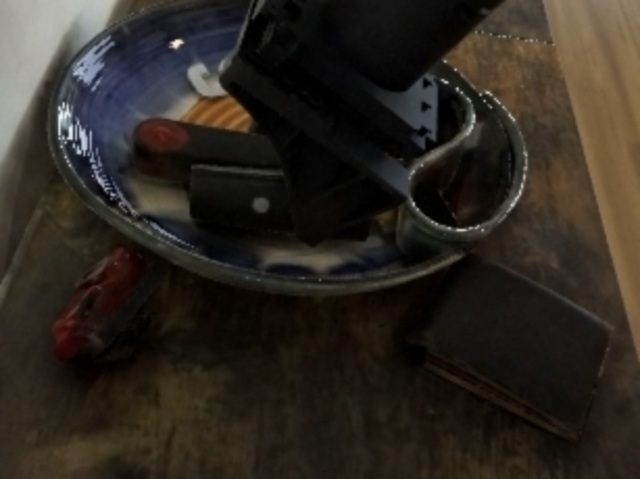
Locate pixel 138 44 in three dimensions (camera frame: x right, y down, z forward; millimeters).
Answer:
(-116, -126, 528)

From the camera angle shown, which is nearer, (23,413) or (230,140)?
(23,413)

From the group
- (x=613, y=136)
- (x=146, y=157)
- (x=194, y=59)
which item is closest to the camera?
(x=146, y=157)

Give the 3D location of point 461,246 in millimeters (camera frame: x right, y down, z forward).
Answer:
(78, 4, 420)

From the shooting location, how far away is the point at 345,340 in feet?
1.371

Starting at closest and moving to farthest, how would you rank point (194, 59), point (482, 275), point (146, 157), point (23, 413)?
1. point (23, 413)
2. point (482, 275)
3. point (146, 157)
4. point (194, 59)

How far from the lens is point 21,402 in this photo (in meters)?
0.376

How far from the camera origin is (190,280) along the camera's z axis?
43.8 centimetres

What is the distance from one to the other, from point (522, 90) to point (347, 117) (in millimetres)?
234

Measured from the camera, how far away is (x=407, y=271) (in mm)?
399

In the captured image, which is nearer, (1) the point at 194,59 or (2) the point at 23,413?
(2) the point at 23,413

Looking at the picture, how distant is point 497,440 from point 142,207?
0.231 metres

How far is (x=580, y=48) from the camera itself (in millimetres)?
2144

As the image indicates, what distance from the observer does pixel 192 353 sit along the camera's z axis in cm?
40.4

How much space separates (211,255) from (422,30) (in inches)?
6.76

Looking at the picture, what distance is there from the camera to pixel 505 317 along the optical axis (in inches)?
16.02

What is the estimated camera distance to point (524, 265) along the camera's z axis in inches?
18.53

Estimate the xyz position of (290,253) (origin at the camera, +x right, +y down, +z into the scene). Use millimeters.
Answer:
(-16, 8, 442)

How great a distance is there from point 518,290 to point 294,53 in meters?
0.183

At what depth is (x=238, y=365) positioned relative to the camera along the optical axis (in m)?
0.401

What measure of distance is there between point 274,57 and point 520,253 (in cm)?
22.4

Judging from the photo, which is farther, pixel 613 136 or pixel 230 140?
pixel 613 136
